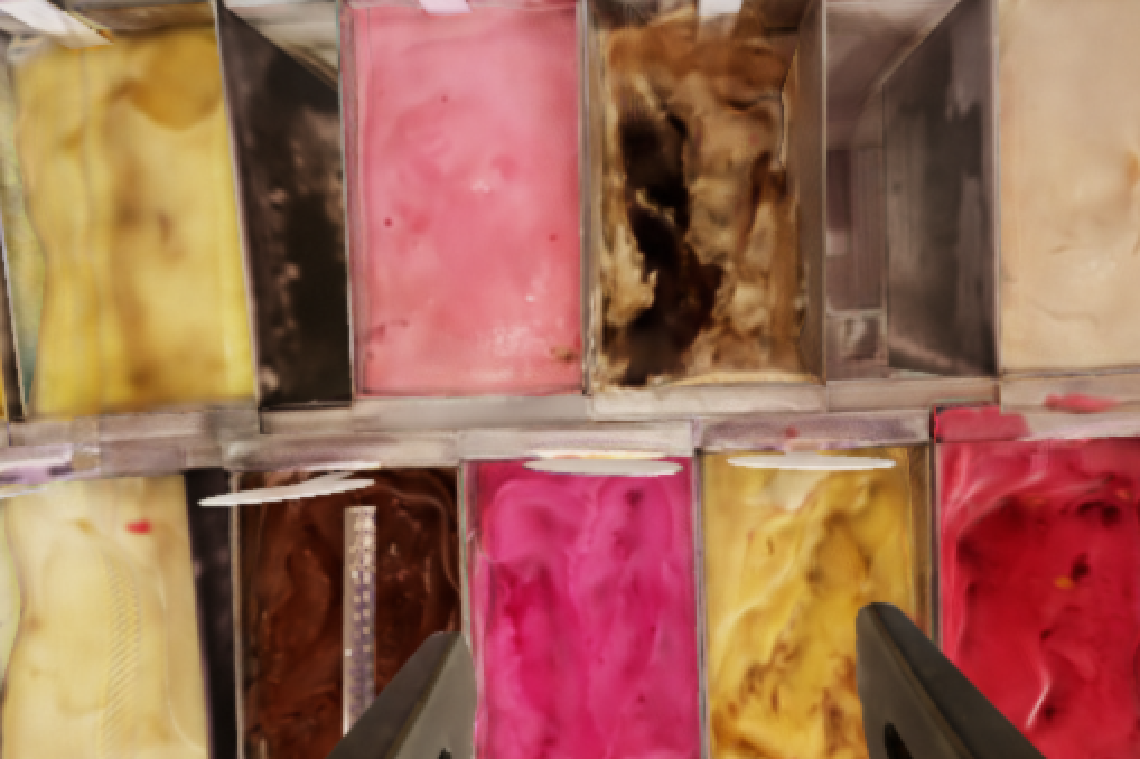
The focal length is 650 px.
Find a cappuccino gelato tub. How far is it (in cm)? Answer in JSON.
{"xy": [661, 204], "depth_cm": 47.0}
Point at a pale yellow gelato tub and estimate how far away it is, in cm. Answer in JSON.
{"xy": [195, 182], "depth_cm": 33.3}
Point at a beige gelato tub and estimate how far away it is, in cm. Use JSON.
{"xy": [1132, 39], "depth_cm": 31.2}
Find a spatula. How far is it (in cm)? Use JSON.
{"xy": [354, 540], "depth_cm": 35.2}
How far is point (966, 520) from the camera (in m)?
0.385
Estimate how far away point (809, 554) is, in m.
0.384
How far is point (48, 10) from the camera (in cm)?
30.4
